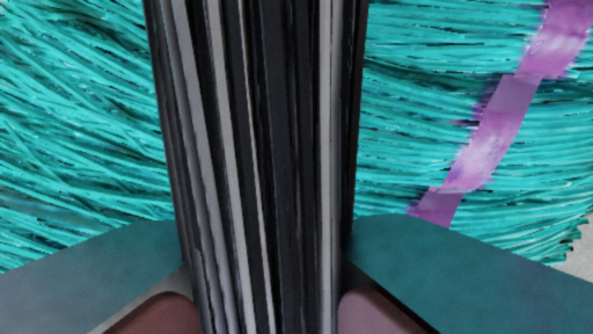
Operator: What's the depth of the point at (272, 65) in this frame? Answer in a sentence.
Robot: It's about 2.7 inches away.
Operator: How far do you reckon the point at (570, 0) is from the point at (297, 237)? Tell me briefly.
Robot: Somewhere around 4.8 inches.
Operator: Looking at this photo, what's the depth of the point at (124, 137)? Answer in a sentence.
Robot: It's roughly 6.7 inches from the lens.
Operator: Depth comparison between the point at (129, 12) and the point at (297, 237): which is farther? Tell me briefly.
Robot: Farther: the point at (129, 12)
